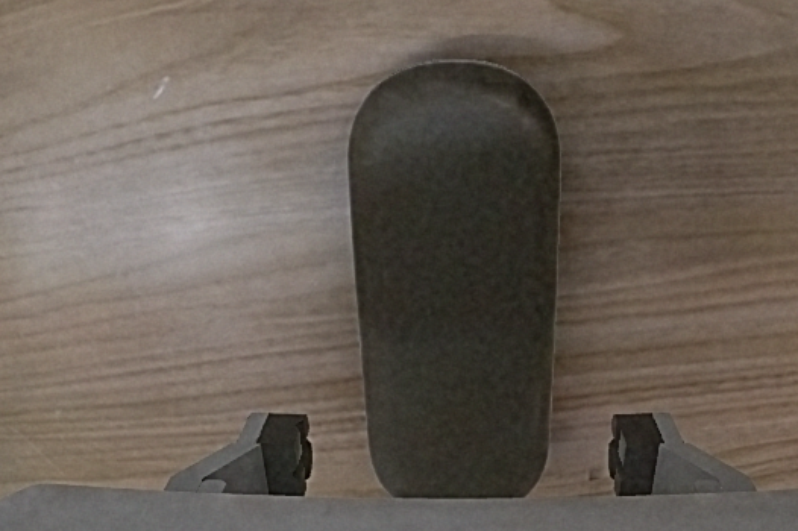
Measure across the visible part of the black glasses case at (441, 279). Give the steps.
Actual size ~ 6.2 cm
Edge pixels: (355, 279), (557, 279)
Size in the image = 557 - 355 = 202 px
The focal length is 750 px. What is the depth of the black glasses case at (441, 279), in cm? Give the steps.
Distance = focal length * actual size / size in the image = 750 * 6.2 / 202 = 23.0 cm
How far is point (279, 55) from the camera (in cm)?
22.4
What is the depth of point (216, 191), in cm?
24.4
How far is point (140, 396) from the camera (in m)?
0.279
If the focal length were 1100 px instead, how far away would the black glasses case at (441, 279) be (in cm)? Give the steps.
Distance = focal length * actual size / size in the image = 1100 * 6.2 / 202 = 33.8 cm
